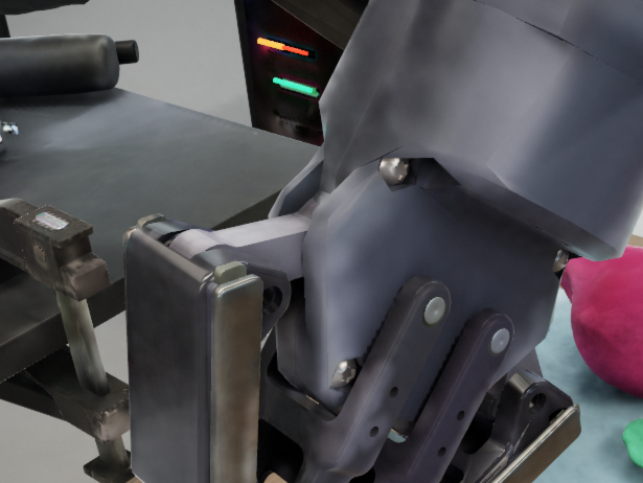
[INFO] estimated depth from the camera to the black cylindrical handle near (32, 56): 0.690 meters
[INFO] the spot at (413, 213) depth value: 0.236 meters
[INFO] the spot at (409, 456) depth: 0.255 meters
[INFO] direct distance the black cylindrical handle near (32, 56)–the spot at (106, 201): 0.154 meters
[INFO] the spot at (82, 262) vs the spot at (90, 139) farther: the spot at (90, 139)
